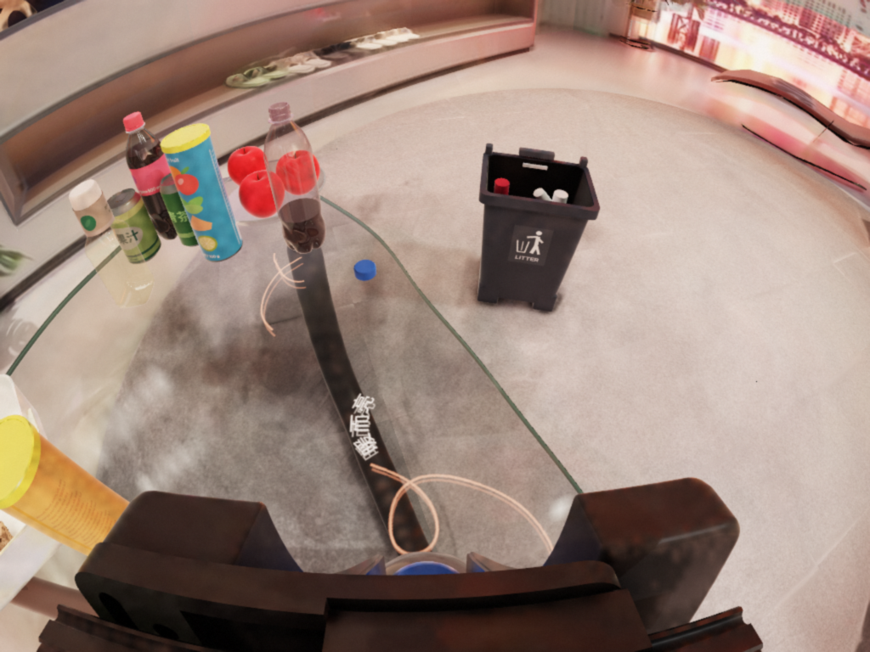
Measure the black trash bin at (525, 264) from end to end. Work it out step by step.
Real size ≈ 36.0 cm
Opposite edges: (526, 302), (545, 150)
Size in the image = √((545 - 526)² + (302 - 150)²) = 153 px
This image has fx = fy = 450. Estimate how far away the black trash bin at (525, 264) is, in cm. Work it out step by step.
Depth = focal length × real size / size in the image = 450 × 36.0 / 153 = 105.9 cm
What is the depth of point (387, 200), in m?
1.405
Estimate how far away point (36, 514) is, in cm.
20.2
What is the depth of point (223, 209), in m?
0.574
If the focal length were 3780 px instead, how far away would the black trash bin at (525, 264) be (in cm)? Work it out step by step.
Depth = focal length × real size / size in the image = 3780 × 36.0 / 153 = 889.4 cm
